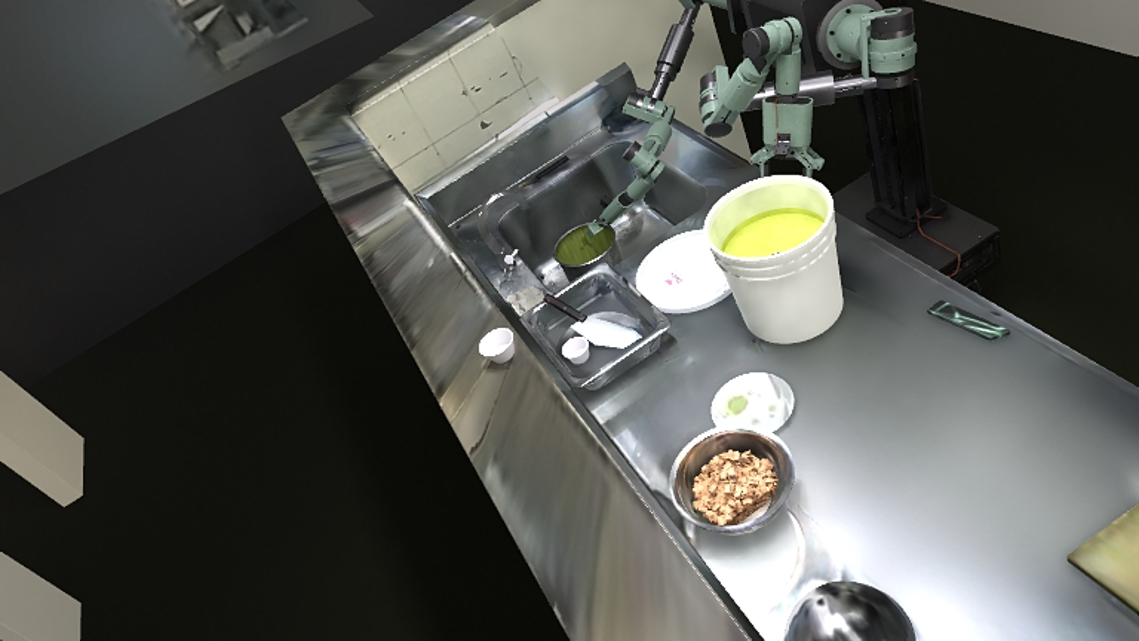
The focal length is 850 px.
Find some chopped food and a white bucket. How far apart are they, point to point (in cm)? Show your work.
Chopped food: at (720, 463), depth ≈ 159.8 cm
White bucket: at (761, 293), depth ≈ 169.6 cm
Gap in the image plane ≈ 34.0 cm
Depth gap = 169.6 - 159.8 = 9.8 cm
Distance = √(gap in the image plane² + depth gap²) = √(34.0² + 9.8²) = 35.4 cm
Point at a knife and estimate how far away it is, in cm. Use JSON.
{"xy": [595, 331], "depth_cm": 201.1}
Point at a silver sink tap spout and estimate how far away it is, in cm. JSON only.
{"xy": [515, 196], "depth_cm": 227.6}
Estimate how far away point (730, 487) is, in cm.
155.3
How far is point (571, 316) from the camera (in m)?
2.042
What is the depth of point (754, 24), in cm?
223.7
